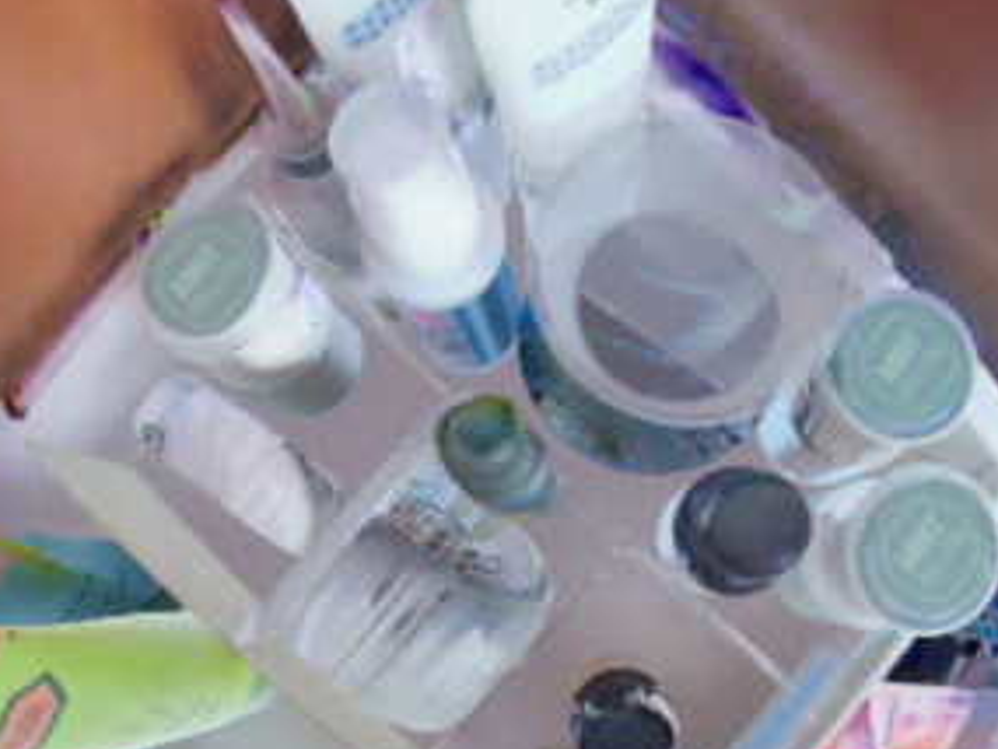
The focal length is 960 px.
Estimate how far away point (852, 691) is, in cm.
21.4
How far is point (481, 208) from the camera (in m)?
0.18
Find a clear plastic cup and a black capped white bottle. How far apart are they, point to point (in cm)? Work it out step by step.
Clear plastic cup: pixel (632, 257), depth ≈ 17.2 cm
Black capped white bottle: pixel (723, 530), depth ≈ 17.2 cm
Offset across the image ≈ 5.2 cm
Depth offset = 17.2 − 17.2 = 0.0 cm
Distance = √(offset across the image² + depth offset²) = √(5.2² + 0.0²) = 5.2 cm
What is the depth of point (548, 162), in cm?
18.5
